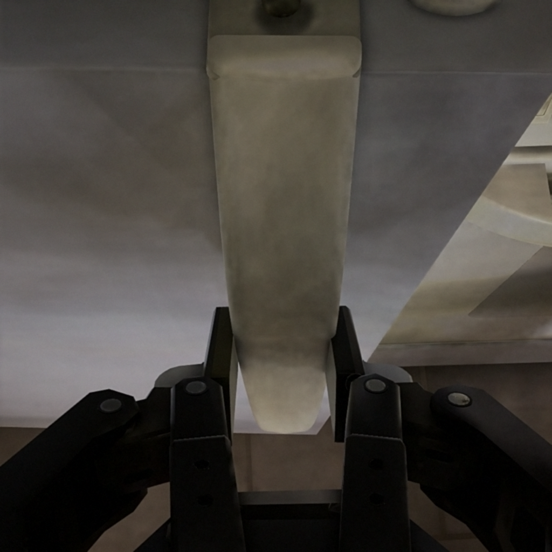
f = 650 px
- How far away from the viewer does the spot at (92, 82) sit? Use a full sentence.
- From where the picture was taken, the spot at (92, 82) is about 12.4 cm away.
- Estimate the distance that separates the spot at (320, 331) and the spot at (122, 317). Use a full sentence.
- A straight line from the spot at (320, 331) to the spot at (122, 317) would be 16.2 cm long.
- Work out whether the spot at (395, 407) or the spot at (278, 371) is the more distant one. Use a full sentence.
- Between the spot at (395, 407) and the spot at (278, 371), the more distant from the lens is the spot at (278, 371).
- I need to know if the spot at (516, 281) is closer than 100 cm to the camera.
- Yes.
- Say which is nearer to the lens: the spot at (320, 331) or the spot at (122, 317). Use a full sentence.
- Between the spot at (320, 331) and the spot at (122, 317), the one more in the foreground is the spot at (320, 331).
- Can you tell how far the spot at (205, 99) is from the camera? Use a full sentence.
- The camera is separated from the spot at (205, 99) by 12.9 cm.
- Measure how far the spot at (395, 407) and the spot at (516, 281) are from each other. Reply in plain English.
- Straight-line distance, the spot at (395, 407) to the spot at (516, 281): 50.9 cm.
